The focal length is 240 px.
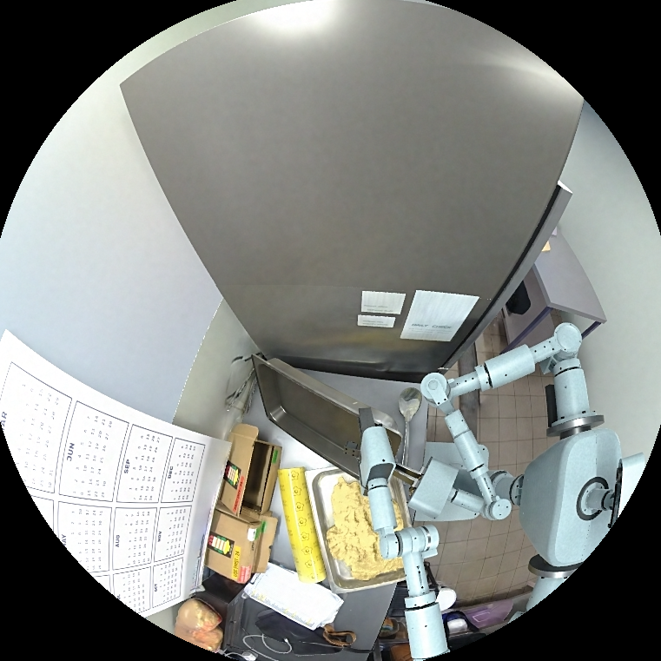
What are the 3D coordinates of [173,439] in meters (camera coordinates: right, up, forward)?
(-0.396, -0.276, 0.459)

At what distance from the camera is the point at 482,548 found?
98.5 centimetres

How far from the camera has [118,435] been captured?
305 mm

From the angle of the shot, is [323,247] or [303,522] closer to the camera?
[323,247]

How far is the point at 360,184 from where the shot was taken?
329mm

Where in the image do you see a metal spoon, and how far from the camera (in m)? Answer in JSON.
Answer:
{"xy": [406, 397], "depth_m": 0.885}

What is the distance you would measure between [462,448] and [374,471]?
0.911ft

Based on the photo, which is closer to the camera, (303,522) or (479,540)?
(303,522)

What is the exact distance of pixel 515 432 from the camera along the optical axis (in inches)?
56.82

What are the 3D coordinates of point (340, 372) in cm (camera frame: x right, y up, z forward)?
(4.3, -18.7, 104.8)

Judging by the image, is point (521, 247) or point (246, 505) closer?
point (521, 247)

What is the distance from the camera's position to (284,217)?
15.82 inches

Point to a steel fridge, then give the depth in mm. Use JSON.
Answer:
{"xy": [321, 221], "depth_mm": 404}

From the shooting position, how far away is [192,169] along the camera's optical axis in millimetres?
306

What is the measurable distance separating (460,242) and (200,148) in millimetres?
506

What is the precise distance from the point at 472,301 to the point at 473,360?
1.620 metres

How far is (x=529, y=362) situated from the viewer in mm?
410

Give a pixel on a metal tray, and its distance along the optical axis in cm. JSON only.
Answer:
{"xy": [322, 480], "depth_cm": 76.6}

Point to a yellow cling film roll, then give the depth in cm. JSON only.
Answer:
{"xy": [294, 500], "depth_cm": 65.0}

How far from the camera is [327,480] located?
2.511 feet

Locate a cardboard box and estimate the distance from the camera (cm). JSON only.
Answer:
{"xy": [233, 534], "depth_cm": 53.3}

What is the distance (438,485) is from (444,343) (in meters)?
0.450
